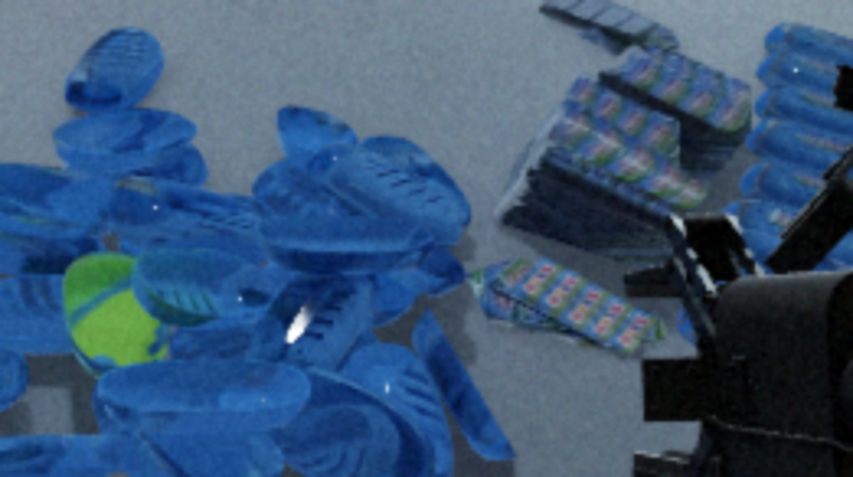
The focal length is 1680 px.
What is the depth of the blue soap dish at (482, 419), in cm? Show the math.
Actual size ≈ 9.9 cm
Edge pixels: (418, 323), (499, 460)
Apparent size = sqrt((499 - 418)^2 + (460 - 323)^2) = 159 px
Distance = focal length * actual size / apparent size = 1680 * 9.9 / 159 = 104.6 cm
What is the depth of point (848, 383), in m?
0.640
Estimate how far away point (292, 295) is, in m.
1.002
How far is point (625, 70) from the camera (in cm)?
129.5
